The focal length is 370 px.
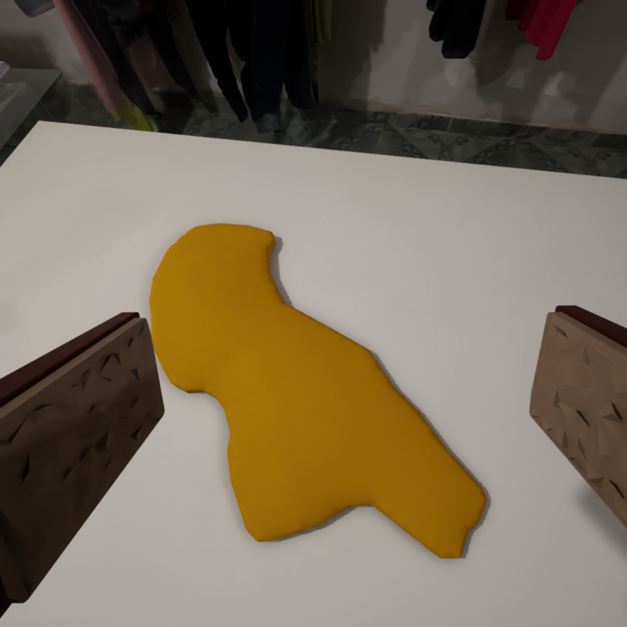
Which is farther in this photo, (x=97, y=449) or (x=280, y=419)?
(x=280, y=419)

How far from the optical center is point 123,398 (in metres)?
0.064

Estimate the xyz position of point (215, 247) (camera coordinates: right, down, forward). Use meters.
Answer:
(-0.101, -0.069, 0.380)

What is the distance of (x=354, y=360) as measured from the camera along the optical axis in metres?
0.323

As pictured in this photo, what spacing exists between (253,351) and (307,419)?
7.6 cm

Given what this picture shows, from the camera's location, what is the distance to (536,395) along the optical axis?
70mm

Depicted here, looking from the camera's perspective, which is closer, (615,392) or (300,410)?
(615,392)

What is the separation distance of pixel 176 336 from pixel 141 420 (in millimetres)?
281

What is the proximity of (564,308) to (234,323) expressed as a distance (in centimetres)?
29.2

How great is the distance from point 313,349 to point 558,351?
26.5cm

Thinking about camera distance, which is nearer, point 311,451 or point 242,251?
point 311,451

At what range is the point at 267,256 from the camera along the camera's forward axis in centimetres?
38.6

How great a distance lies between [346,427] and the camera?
292 millimetres

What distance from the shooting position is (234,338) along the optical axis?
1.073 feet

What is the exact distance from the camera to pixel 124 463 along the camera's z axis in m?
0.064

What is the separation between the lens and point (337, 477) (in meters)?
0.279

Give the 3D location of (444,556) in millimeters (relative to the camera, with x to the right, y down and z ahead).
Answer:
(94, 176, 264)

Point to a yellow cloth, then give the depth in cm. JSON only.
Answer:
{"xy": [310, 460], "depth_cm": 28.3}
